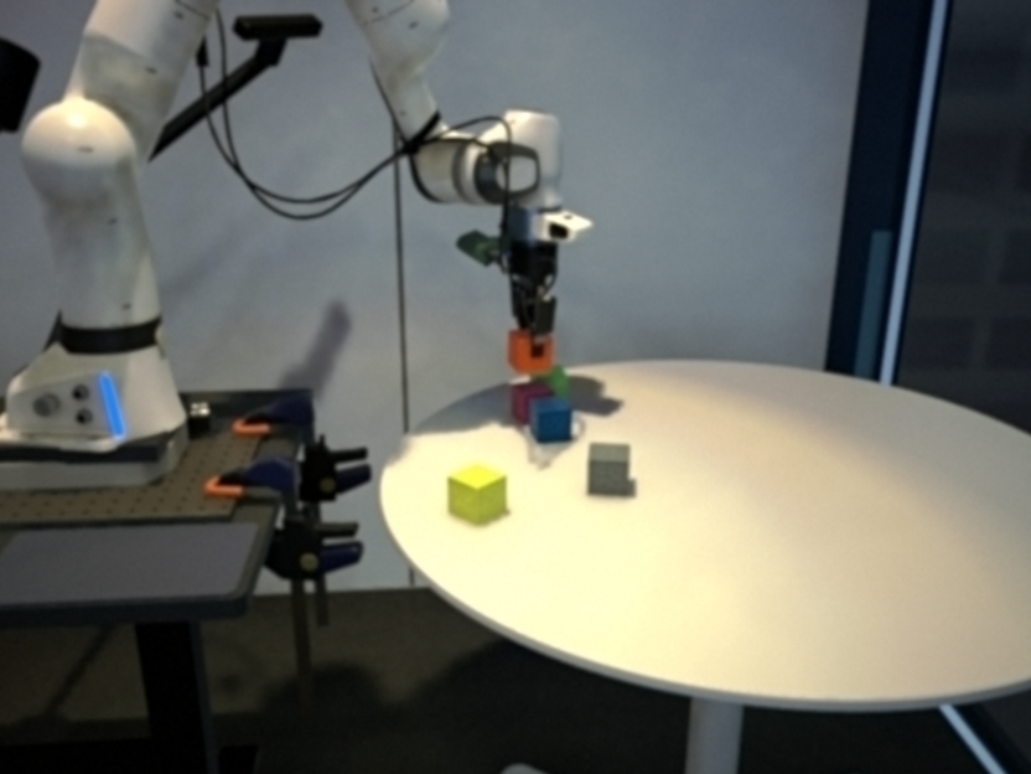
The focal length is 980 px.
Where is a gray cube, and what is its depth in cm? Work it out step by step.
Location: (604, 474)
Edges: (608, 444), (608, 495)
Size in the image = 495 − 444 = 51 px
True size ≈ 7.0 cm
Distance = focal length × true size ÷ size in the image = 980 × 7.0 ÷ 51 = 134.5 cm
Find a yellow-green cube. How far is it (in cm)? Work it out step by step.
Location: (471, 501)
Edges: (447, 494), (506, 494)
Size in the image = 506 − 447 = 59 px
True size ≈ 7.4 cm
Distance = focal length × true size ÷ size in the image = 980 × 7.4 ÷ 59 = 122.9 cm
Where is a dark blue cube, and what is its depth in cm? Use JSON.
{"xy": [554, 423], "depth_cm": 143.8}
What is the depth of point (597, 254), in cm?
217.9
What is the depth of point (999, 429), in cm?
151.0
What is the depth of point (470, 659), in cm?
215.4
